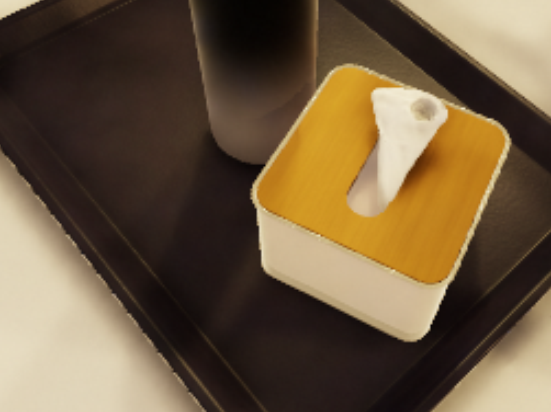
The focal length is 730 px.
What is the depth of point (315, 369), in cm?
41.9
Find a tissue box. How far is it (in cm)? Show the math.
Pixel: (372, 204)
Edges: (320, 299), (421, 91)
Apparent size = √((421 − 320)² + (299 − 91)²) = 231 px
True size ≈ 13.8 cm
Distance from the camera = focal length × true size / apparent size = 730 × 13.8 / 231 = 43.6 cm
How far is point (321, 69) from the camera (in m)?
0.560
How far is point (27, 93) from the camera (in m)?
0.525
